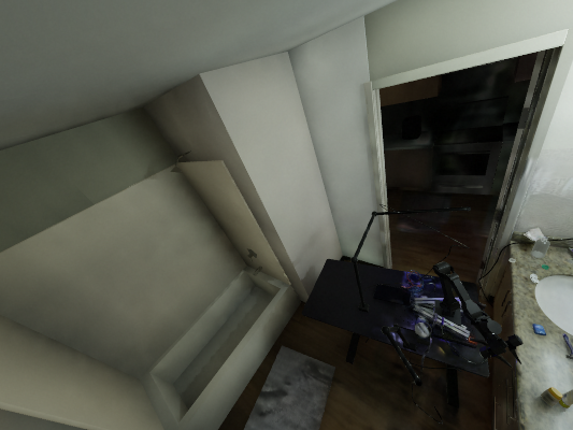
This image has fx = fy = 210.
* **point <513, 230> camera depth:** 1.32 m
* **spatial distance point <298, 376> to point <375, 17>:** 2.84 m
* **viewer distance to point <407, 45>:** 1.13 m
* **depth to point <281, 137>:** 1.69 m
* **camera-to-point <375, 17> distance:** 1.15 m
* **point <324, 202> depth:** 2.29 m
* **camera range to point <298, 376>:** 1.96 m
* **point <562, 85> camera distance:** 0.83 m
